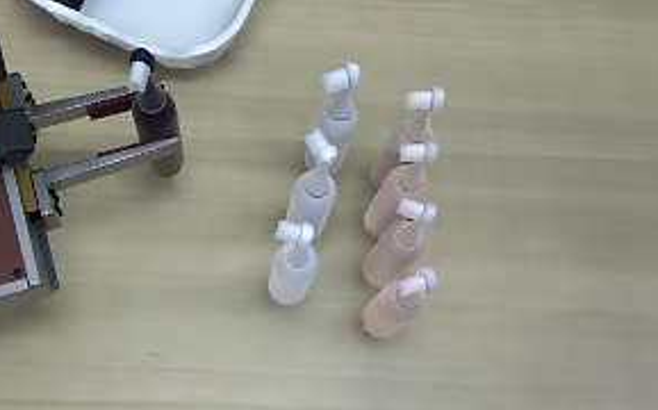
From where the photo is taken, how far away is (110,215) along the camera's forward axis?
801 mm

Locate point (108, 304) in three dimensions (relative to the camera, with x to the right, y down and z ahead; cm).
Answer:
(-14.0, 6.3, 79.0)

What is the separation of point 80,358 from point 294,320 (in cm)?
13.6

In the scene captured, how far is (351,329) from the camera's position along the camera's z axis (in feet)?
2.623

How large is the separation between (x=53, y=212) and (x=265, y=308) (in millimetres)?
190

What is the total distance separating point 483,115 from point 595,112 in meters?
0.076

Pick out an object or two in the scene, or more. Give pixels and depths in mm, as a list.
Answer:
- white electric toothbrush (319, 192): 669 mm
- pink electric toothbrush (406, 242): 667 mm
- black electric toothbrush (151, 112): 641 mm

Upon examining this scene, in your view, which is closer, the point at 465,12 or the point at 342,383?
the point at 342,383

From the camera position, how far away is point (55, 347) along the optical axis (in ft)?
2.568

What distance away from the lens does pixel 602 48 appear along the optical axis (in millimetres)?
849

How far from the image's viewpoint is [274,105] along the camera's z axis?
823 millimetres

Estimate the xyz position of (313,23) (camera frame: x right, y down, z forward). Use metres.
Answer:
(-0.011, -0.123, 0.837)

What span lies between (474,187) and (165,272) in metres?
0.210

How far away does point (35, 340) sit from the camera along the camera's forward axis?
782 mm

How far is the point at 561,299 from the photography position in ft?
2.670

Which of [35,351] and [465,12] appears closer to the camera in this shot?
[35,351]

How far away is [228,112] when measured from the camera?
820mm
